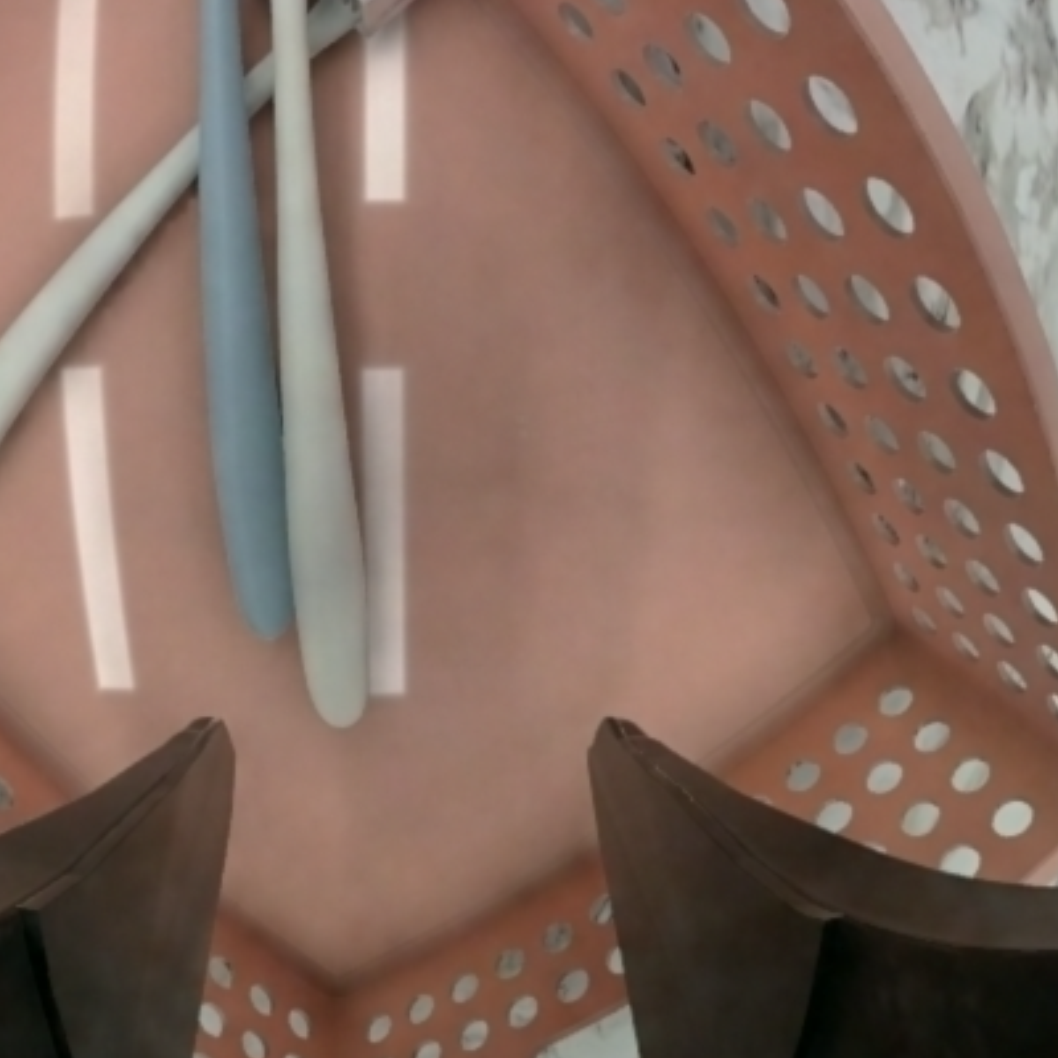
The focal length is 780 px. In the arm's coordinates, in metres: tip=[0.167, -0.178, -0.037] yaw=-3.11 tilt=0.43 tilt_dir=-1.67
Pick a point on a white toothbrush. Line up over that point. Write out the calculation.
White toothbrush: at (339, 644)
Going straight down, the gripper lands at: (399, 576)
Error right in the image ~ -0.012 m
Error up in the image ~ -0.011 m
Image right, in the arm's axes = (cos(yaw), sin(yaw)) = (cos(-3.11), sin(-3.11)) = (-1.000, -0.032)
Image up, in the arm's axes = (-sin(yaw), cos(yaw)) = (0.032, -1.000)
Move = error right * image right + error up * image up = -0.012 * (-1.000, -0.032) + (-0.011) * (0.032, -1.000) = (0.012, 0.011) m
Target = tip + move = (0.167, -0.178) + (0.012, 0.011) = (0.179, -0.167) m
Distance to move = sqrt(0.012**2 + 0.011**2) = 0.016 m
Lined up to begin with (within 0.02 m)? 0.016 < 0.02, so yes
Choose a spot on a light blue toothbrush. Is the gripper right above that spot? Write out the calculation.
Light blue toothbrush: at (223, 133)
Going straight down, the gripper lands at: (399, 576)
Error right in the image ~ -0.031 m
Error up in the image ~ 0.089 m
Image right, in the arm's axes = (cos(yaw), sin(yaw)) = (cos(-3.11), sin(-3.11)) = (-1.000, -0.032)
Image up, in the arm's axes = (-sin(yaw), cos(yaw)) = (0.032, -1.000)
Move = error right * image right + error up * image up = -0.031 * (-1.000, -0.032) + 0.089 * (0.032, -1.000) = (0.034, -0.088) m
Target = tip + move = (0.167, -0.178) + (0.034, -0.088) = (0.201, -0.266) m
Distance to move = sqrt(0.034**2 + (-0.088)**2) = 0.094 m
Lined up (within 0.02 m)? 0.094 >= 0.02, so no
